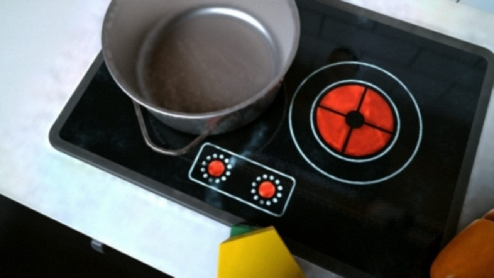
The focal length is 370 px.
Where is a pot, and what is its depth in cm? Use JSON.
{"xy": [245, 70], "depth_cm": 27.5}
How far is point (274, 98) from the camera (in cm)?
25.8
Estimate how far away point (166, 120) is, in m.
0.24
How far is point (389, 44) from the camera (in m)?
0.28
